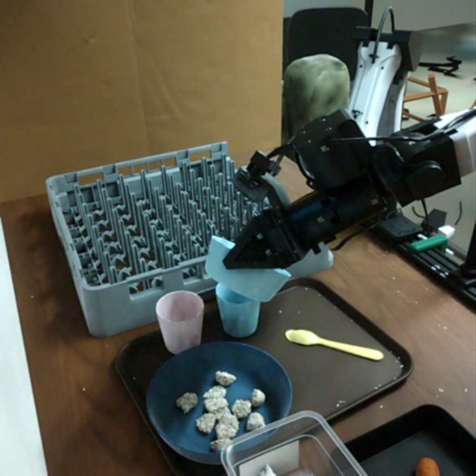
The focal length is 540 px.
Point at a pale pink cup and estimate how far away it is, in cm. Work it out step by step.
Position in the image: (175, 328)
Endpoints: (160, 327), (203, 315)
Span in the image = √((203 − 160)² + (327 − 315)²) = 45 px
Real span ≈ 6.9 cm
Distance = focal length × real span ÷ span in the image = 540 × 6.9 ÷ 45 = 82.8 cm
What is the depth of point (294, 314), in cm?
95.9
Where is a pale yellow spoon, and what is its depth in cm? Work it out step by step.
Position in the image: (307, 338)
Endpoints: (285, 333), (382, 354)
Span in the image = √((382 − 285)² + (354 − 333)²) = 99 px
Real span ≈ 16.1 cm
Distance = focal length × real span ÷ span in the image = 540 × 16.1 ÷ 99 = 87.8 cm
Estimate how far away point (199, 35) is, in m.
1.367
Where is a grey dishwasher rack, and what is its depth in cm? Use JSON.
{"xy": [137, 310], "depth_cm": 93.4}
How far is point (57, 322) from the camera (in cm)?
96.9
